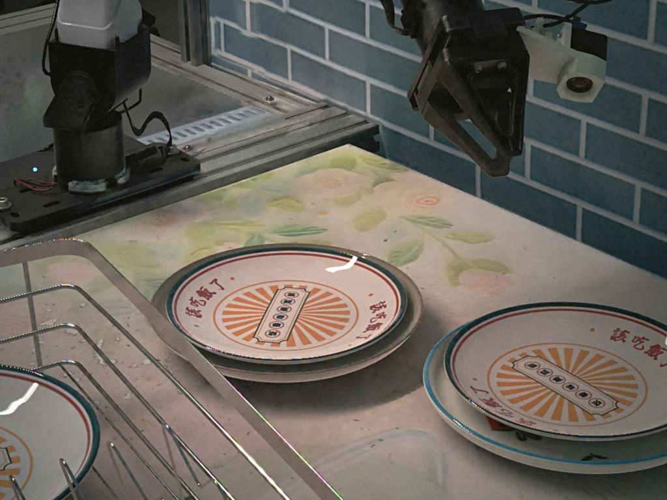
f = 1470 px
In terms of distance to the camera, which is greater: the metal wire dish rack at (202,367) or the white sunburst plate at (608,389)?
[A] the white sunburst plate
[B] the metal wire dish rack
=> [A] the white sunburst plate
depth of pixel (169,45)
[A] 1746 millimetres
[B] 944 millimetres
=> [A] 1746 millimetres
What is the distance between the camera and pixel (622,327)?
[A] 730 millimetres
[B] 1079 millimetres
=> [B] 1079 millimetres
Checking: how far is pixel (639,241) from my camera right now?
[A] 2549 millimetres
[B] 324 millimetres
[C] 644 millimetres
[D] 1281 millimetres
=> [D] 1281 millimetres
